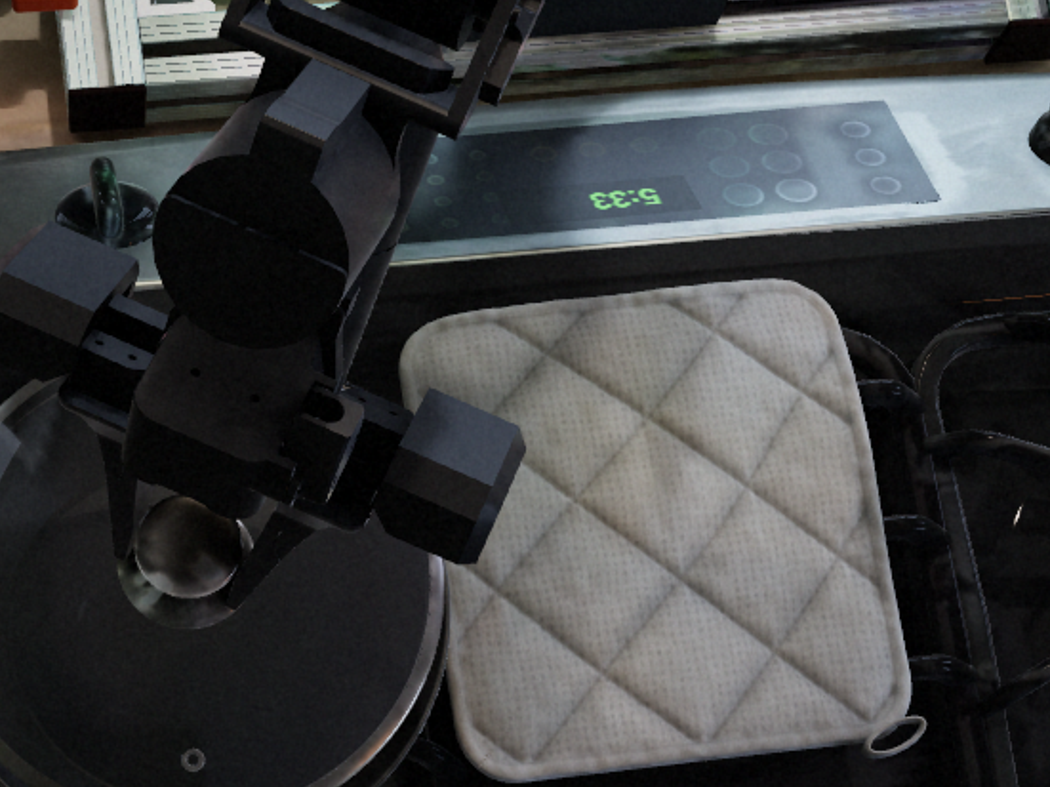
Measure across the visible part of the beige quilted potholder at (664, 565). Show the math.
Physical size ≈ 20.3 cm
Endpoints: (622, 293), (695, 761)
Size in pixels = √((695 − 622)² + (761 − 293)²) = 474 px
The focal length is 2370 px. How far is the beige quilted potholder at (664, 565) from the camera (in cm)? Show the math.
Depth = focal length × physical size / size in pixels = 2370 × 20.3 / 474 = 101.5 cm
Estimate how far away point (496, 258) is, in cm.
105.4
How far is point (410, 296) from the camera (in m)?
1.047
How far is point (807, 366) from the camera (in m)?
0.983
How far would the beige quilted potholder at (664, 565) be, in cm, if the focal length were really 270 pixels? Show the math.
Depth = focal length × physical size / size in pixels = 270 × 20.3 / 474 = 11.6 cm
